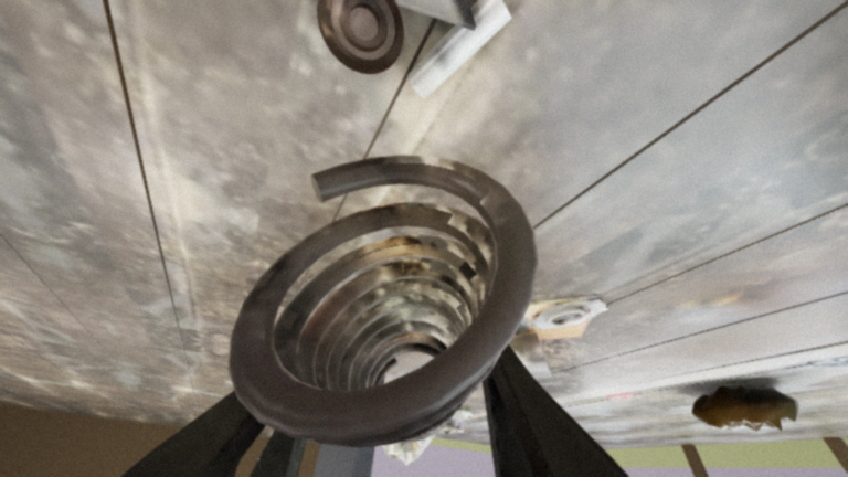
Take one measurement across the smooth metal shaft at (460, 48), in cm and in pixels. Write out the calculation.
Physical size ≈ 1.8 cm
Endpoints: (447, 33), (469, 57)
Size in the image = √((469 - 447)² + (57 - 33)²) = 33 px
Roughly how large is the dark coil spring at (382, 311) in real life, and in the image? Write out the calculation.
Physical size ≈ 5.8 cm
Endpoints: (314, 440), (461, 163)
Size in the image = √((461 - 314)² + (440 - 163)²) = 314 px
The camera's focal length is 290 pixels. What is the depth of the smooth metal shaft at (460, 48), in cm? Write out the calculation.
Distance from the camera = focal length · physical size / size in the image = 290 · 1.8 / 33 = 15.8 cm
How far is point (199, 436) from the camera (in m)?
0.067
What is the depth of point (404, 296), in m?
0.127
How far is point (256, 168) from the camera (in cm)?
26.7
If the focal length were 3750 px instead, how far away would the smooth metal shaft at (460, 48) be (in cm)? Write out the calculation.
Distance from the camera = focal length · physical size / size in the image = 3750 · 1.8 / 33 = 204.5 cm
